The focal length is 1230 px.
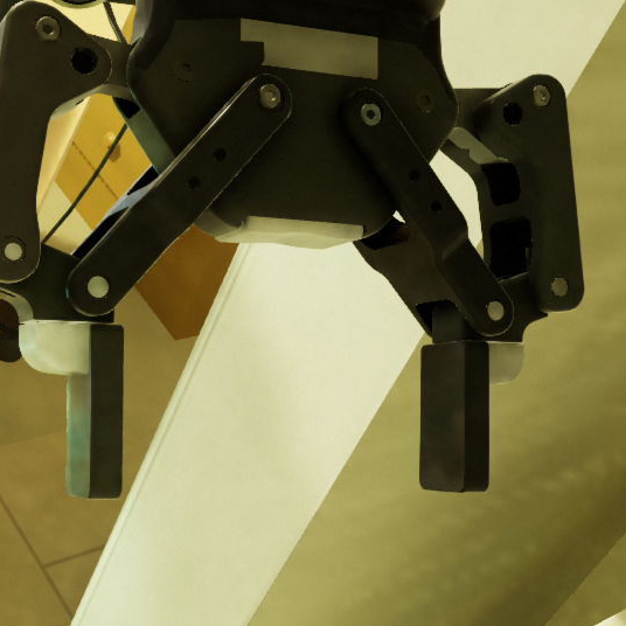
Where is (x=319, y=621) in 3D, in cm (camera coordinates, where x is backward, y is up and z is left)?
(-82.5, -20.8, -0.4)

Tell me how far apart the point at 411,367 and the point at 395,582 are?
29.0cm

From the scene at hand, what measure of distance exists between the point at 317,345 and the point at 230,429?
9.6cm

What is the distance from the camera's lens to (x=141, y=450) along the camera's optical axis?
88.13 inches

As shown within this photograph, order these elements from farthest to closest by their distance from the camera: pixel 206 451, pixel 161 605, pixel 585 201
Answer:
pixel 161 605 → pixel 206 451 → pixel 585 201

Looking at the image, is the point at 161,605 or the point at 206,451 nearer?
the point at 206,451

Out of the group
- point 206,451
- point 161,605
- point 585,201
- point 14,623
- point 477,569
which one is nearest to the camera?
point 585,201

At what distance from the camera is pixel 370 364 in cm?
62.8

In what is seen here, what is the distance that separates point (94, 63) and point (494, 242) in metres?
0.120

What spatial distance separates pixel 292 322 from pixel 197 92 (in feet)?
1.279

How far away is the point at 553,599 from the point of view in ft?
3.952

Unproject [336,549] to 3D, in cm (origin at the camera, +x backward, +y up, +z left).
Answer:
(-74.4, -14.4, -1.5)

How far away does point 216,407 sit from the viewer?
2.359 ft

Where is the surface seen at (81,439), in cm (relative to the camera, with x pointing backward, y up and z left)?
(-26.5, -2.8, 5.0)

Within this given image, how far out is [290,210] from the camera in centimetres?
28.1

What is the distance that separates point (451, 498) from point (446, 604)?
0.215m

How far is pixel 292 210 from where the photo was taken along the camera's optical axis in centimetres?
28.2

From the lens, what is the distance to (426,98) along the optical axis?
299 millimetres

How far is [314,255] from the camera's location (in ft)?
2.092

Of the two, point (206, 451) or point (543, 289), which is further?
point (206, 451)

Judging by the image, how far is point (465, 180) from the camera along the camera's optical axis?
564 millimetres

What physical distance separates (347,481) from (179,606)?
0.600 feet

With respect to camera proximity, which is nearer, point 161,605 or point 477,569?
point 161,605
